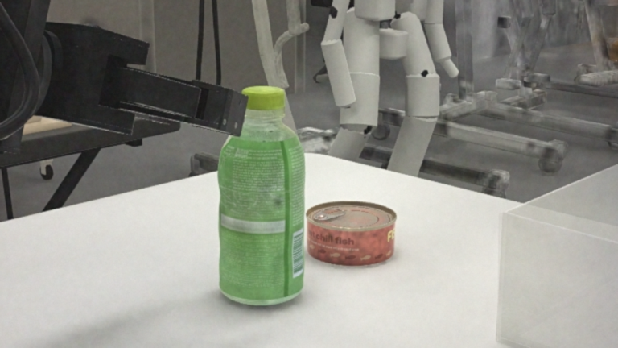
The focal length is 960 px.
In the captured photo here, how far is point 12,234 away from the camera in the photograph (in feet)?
2.741

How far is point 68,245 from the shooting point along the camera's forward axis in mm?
809

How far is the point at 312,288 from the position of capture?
2.367 ft

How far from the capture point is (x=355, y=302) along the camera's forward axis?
697 millimetres

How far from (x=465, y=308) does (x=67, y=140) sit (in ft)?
3.338

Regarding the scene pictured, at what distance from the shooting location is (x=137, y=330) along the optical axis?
0.646 m

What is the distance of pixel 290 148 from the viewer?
66.6 cm

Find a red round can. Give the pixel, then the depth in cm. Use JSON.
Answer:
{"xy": [368, 232], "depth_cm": 76.1}

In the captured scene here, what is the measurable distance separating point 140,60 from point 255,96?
0.134m

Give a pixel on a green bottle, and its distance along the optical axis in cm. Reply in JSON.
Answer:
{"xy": [249, 258], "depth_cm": 67.4}

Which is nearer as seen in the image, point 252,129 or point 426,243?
point 252,129

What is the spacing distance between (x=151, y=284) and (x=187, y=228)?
13.5cm

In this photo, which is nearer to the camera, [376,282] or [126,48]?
[126,48]

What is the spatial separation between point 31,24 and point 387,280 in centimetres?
35.1

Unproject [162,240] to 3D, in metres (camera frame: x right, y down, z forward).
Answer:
(-0.126, 0.057, 0.823)

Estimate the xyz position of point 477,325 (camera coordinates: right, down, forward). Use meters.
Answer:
(0.116, 0.105, 0.660)

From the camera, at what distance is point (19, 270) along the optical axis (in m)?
0.752

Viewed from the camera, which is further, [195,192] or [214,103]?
[195,192]

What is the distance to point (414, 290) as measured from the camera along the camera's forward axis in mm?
720
